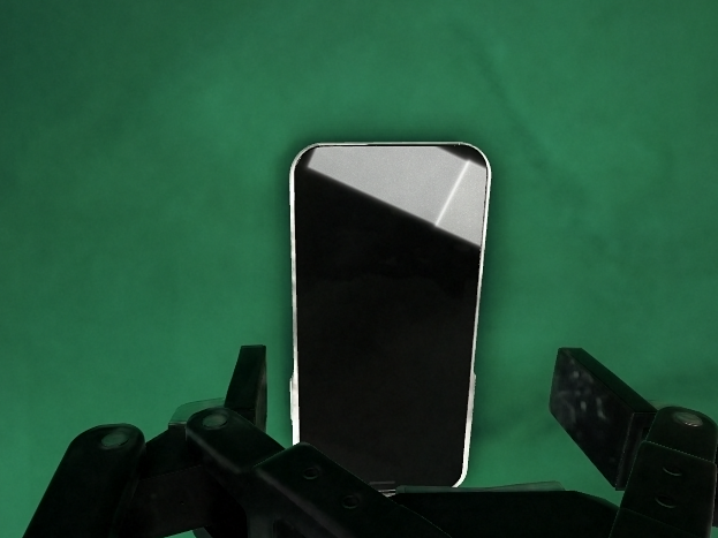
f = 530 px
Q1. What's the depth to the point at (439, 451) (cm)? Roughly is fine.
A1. around 22 cm

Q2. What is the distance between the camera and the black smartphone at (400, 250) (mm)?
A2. around 198 mm

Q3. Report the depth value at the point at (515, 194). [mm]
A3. around 207 mm

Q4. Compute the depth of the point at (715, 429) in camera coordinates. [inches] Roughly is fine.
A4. around 5 in

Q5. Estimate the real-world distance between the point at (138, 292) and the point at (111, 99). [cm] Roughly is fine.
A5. around 7 cm

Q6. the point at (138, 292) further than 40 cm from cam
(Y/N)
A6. N

